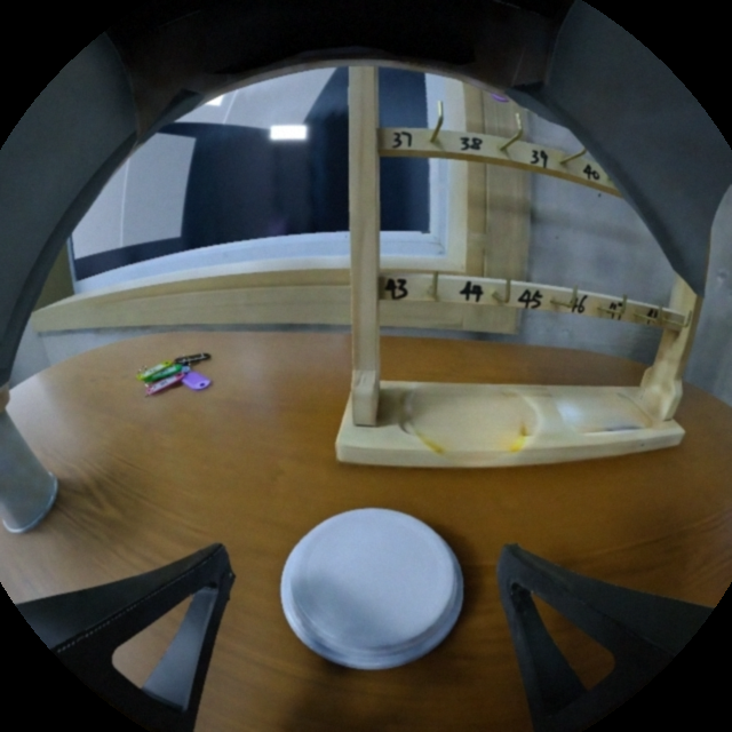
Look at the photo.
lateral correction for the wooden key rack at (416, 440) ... Right
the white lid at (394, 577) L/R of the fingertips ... Right
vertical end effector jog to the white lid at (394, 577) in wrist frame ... 2 centimetres down
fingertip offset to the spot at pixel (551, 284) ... 25 centimetres to the right / 14 centimetres up / 28 centimetres forward
